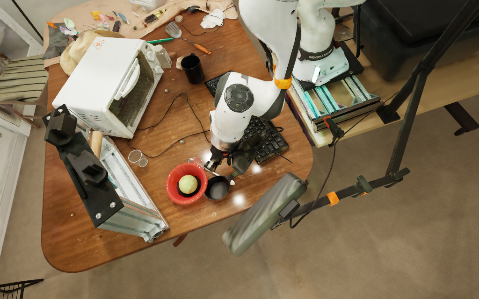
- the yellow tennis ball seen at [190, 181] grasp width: 6.3 cm
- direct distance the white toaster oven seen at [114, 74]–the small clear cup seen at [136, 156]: 30.9 cm
